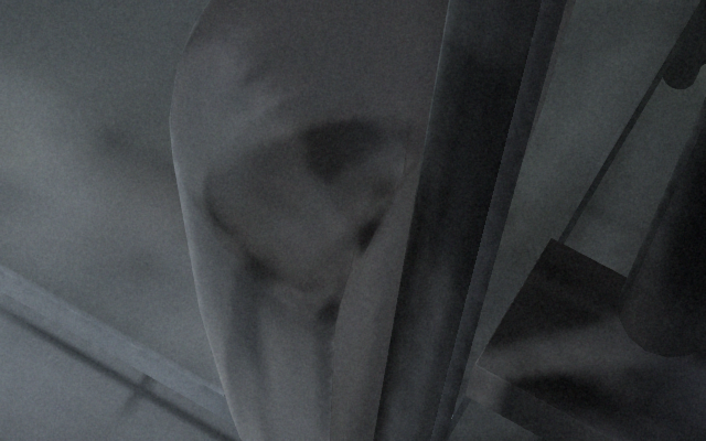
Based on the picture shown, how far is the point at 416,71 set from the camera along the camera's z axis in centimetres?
69.0

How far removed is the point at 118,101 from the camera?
1.102 metres

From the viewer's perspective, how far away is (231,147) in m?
0.688

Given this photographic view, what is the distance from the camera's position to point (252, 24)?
2.278 feet

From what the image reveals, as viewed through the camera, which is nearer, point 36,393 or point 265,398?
point 265,398

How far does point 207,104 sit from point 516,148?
5.29 inches

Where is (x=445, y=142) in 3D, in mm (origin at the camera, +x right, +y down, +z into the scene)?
(33, -28, 631)

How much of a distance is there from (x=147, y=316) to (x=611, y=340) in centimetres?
43.9

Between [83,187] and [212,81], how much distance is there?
394mm

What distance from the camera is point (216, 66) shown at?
0.695 meters

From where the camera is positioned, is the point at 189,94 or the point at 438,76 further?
the point at 189,94

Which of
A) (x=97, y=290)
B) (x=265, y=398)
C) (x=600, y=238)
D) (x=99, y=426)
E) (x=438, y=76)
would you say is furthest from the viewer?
(x=600, y=238)

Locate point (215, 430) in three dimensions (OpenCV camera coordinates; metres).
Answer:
(-0.098, 0.150, 1.242)

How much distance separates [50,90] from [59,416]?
0.860ft

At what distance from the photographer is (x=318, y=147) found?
0.678 meters

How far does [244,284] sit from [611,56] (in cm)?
48.6

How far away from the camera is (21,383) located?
125.2 cm

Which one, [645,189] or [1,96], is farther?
[645,189]

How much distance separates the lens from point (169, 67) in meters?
1.115

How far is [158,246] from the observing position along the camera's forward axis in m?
1.055

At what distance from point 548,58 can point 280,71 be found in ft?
0.440

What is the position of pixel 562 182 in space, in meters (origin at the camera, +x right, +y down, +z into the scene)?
(0.131, -0.024, 1.091)

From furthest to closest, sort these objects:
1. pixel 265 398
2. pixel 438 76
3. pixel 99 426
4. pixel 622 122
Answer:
pixel 99 426 > pixel 622 122 > pixel 265 398 > pixel 438 76
